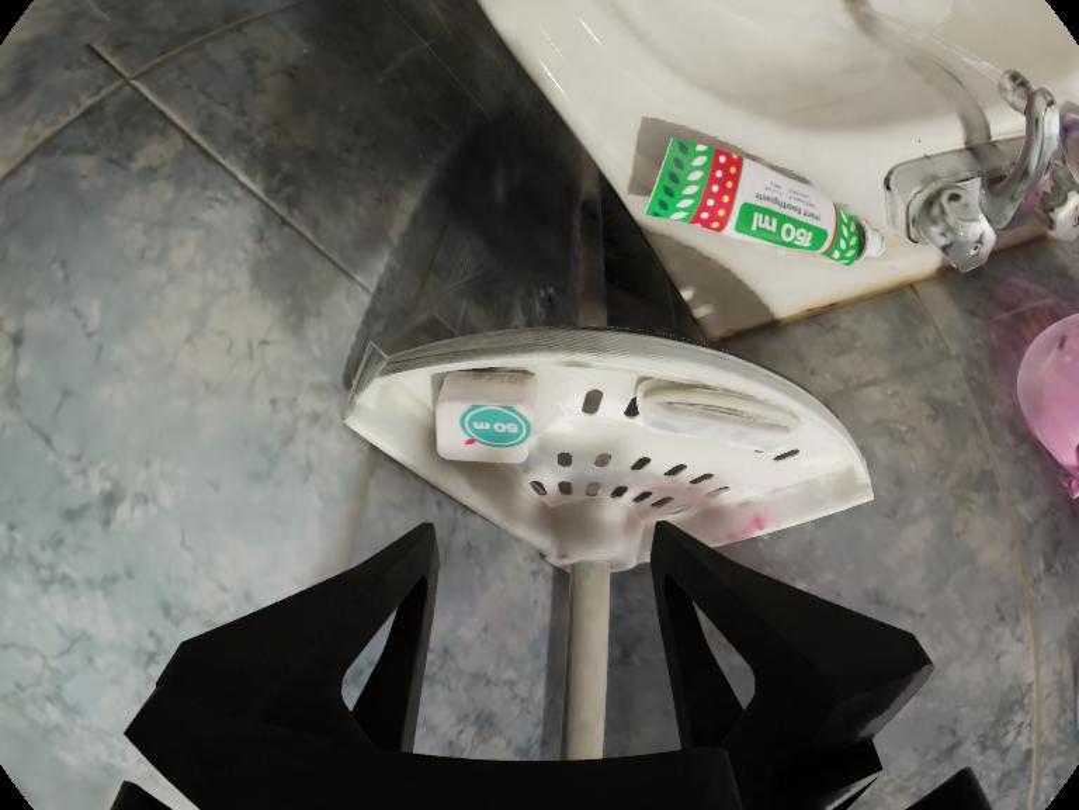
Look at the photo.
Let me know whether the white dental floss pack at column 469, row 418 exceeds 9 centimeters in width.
nope

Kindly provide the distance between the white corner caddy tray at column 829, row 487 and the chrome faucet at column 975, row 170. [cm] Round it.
23 centimeters

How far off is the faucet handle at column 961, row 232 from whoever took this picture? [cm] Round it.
16 centimeters

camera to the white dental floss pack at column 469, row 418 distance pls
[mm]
174 millimeters

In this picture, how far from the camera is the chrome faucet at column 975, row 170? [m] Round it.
0.15 meters

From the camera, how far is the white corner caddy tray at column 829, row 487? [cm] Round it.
22 centimeters

